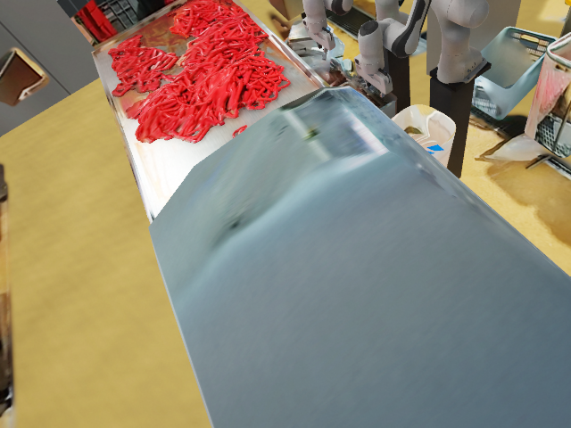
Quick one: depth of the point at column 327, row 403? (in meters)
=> Maybe 0.740 m.
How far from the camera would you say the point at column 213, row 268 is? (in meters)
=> I'd say 1.029 m.
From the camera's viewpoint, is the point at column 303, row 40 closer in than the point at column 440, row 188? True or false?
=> False
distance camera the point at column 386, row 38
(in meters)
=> 1.406 m from the camera.
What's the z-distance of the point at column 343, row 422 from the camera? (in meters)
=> The depth is 0.715 m.
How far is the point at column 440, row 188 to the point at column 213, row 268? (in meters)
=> Close to 0.616 m.
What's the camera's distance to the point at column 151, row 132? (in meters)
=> The point at column 151, row 132 sits about 2.211 m away.
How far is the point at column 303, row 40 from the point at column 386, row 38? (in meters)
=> About 1.029 m apart.
